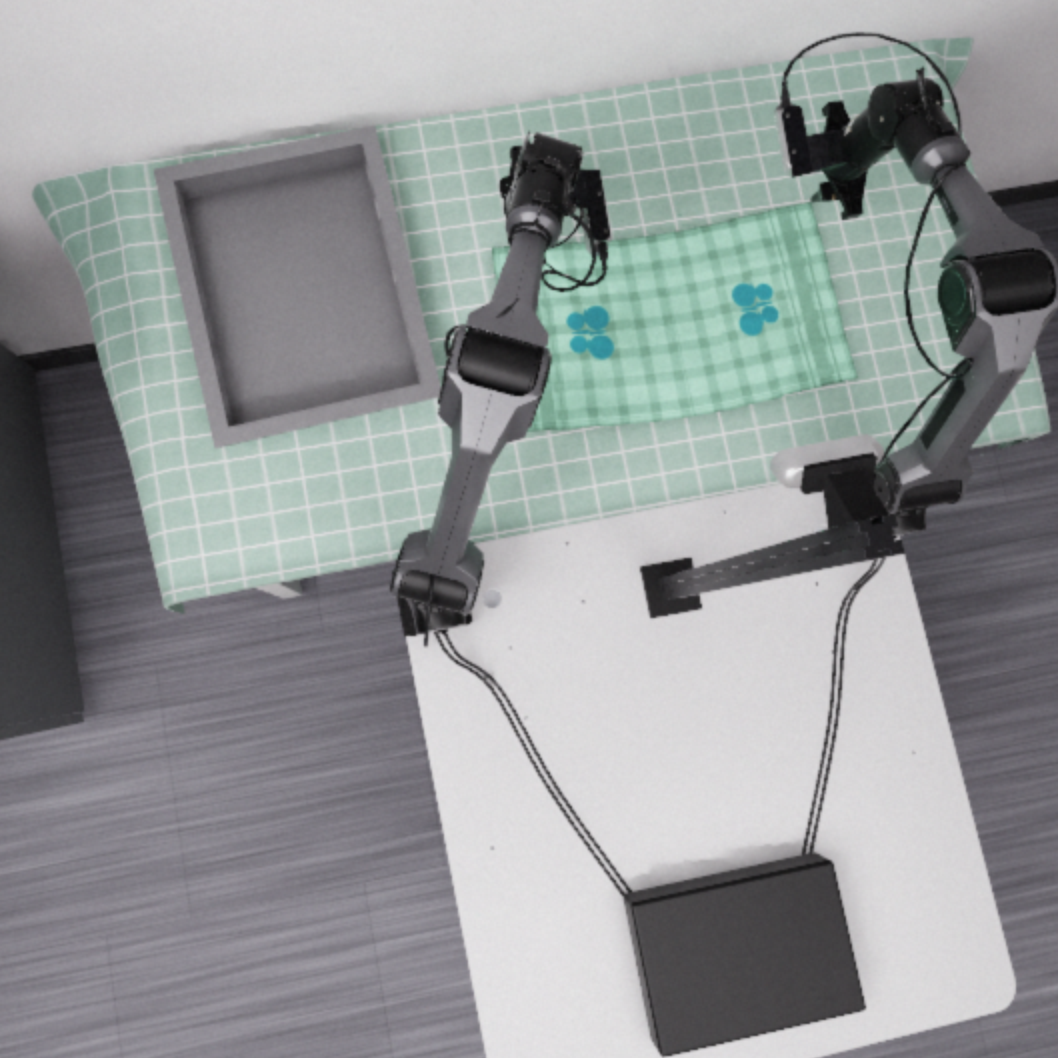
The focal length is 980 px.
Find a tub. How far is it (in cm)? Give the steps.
Pixel: (321, 321)
Edge pixels: (267, 146), (329, 423)
Size in the image = √((329 − 267)² + (423 − 146)²) = 284 px
Physical size ≈ 38.2 cm
Distance from the camera = focal length × physical size ÷ size in the image = 980 × 38.2 ÷ 284 = 131.8 cm
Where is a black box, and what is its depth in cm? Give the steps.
Pixel: (697, 945)
Edge pixels: (638, 976), (847, 930)
Size in the image = √((847 − 638)² + (976 − 930)²) = 214 px
Physical size ≈ 26.5 cm
Distance from the camera = focal length × physical size ÷ size in the image = 980 × 26.5 ÷ 214 = 121.4 cm
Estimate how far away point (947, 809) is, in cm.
128.0
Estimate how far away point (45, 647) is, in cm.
175.5
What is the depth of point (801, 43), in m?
1.387
